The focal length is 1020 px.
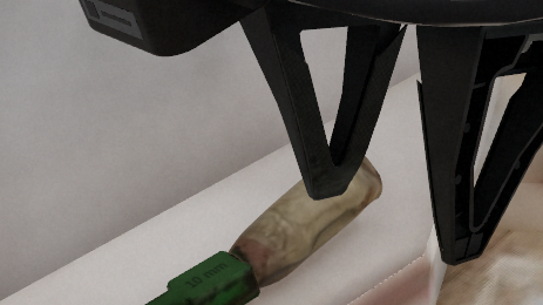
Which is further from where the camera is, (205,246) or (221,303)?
(205,246)

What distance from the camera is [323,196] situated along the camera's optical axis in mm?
331

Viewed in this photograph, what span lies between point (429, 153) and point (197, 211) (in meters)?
0.262

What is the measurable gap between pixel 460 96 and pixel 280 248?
0.650 ft

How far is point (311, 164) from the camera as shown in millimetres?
322

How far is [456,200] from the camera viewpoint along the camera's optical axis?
283mm

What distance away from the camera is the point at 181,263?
0.477m

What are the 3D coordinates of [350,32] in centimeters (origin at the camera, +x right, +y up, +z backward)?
(2.6, 4.0, -33.9)

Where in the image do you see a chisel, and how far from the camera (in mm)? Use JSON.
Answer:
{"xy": [225, 293], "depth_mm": 424}

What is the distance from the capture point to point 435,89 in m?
0.255

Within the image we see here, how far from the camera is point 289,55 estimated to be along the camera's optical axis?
1.000 ft

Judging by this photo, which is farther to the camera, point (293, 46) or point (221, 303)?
point (221, 303)

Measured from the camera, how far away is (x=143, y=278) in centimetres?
47.1

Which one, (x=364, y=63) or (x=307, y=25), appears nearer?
(x=307, y=25)

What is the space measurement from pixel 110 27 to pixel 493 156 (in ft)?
0.379

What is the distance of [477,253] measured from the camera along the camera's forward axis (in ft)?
0.968

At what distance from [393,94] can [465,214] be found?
0.325 meters

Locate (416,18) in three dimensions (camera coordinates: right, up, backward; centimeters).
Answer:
(2.7, 2.5, -18.6)
